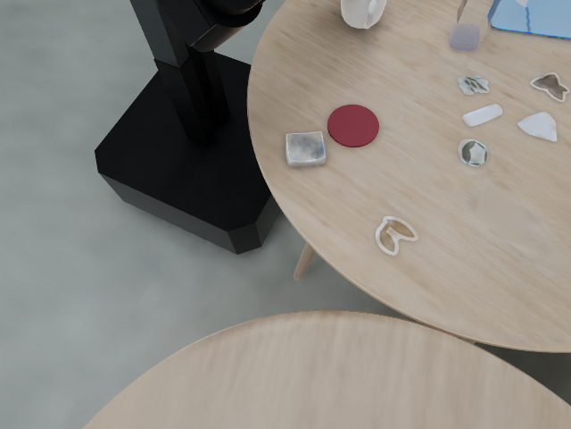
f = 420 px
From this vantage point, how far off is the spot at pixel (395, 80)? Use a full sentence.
Relative to the camera, the spot at pixel (395, 80) sits at a depth of 0.77 m.
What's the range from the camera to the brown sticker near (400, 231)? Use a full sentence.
The brown sticker near (400, 231) has a depth from the camera of 0.64 m.
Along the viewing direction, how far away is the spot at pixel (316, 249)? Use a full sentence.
The depth at the spot at pixel (316, 249) is 0.64 m.
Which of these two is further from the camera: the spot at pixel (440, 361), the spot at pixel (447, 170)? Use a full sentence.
Between the spot at pixel (447, 170) and the spot at pixel (440, 361), the one that lies farther from the camera is the spot at pixel (447, 170).
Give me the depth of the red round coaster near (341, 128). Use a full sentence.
The distance from the camera to the red round coaster near (341, 128) is 0.72 m.
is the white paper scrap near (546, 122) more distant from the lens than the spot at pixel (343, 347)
yes
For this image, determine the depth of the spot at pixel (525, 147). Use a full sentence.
The distance between the camera and the spot at pixel (525, 147) comes out to 0.70 m.
